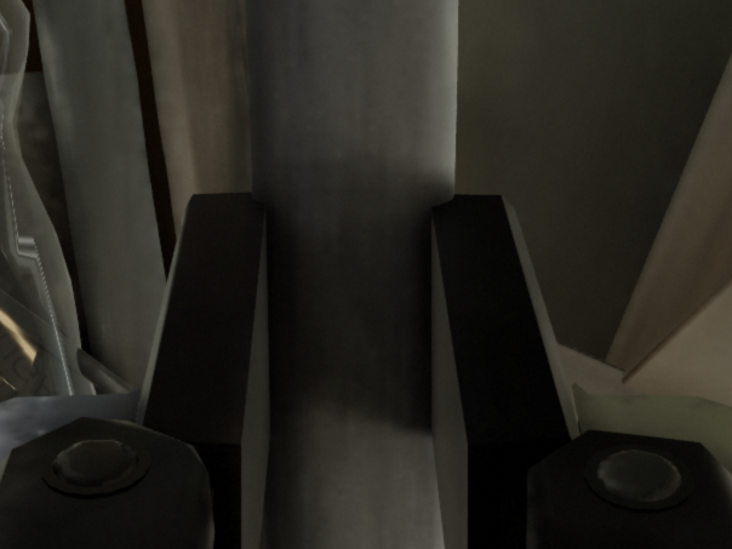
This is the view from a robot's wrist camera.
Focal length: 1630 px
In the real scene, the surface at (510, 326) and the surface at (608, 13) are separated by fifty-one centimetres, point to point.
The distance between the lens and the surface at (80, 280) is twenty-six centimetres.
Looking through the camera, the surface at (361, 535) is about fourteen centimetres away.
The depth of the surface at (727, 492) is eight centimetres.
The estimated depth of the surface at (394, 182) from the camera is twelve centimetres.
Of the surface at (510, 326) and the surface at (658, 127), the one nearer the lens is the surface at (510, 326).
